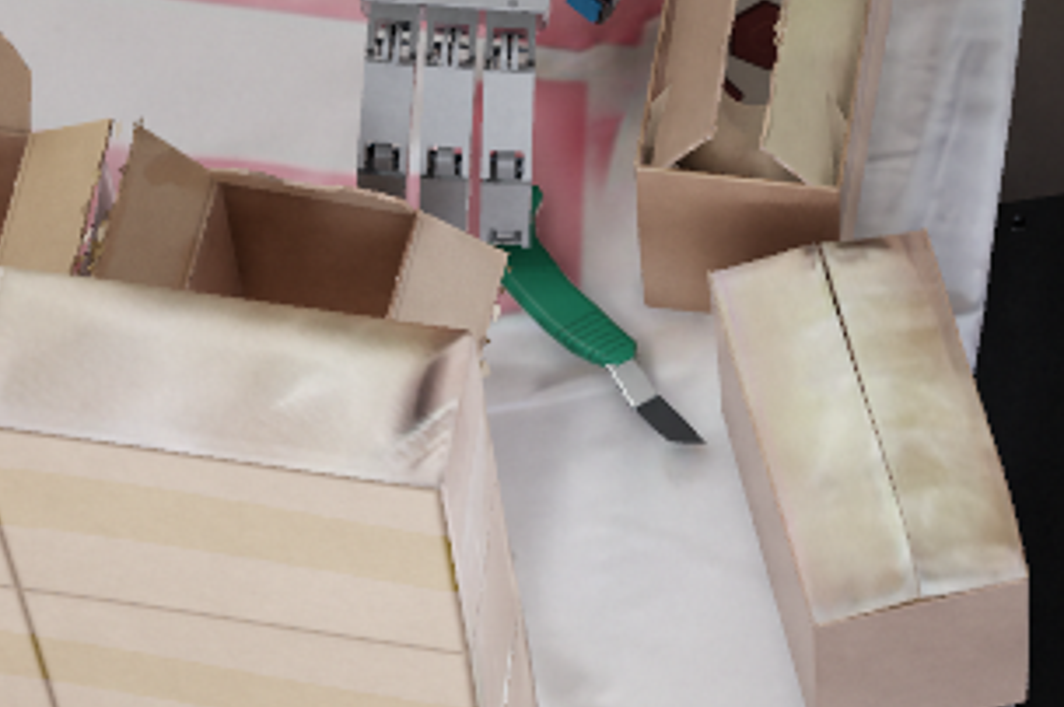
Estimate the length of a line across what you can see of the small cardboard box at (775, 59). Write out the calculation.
Real span ≈ 12.5 cm
Opposite edges: (658, 40), (877, 77)
Span in pixels = √((877 − 658)² + (77 − 40)²) = 222 px
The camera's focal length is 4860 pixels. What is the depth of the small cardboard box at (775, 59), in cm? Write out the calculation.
Depth = focal length × real span / span in pixels = 4860 × 12.5 / 222 = 273.6 cm
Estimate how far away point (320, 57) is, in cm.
274.3
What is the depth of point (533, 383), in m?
2.64
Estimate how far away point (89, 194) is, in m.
2.50
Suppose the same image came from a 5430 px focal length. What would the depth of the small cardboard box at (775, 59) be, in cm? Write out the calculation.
Depth = focal length × real span / span in pixels = 5430 × 12.5 / 222 = 305.7 cm
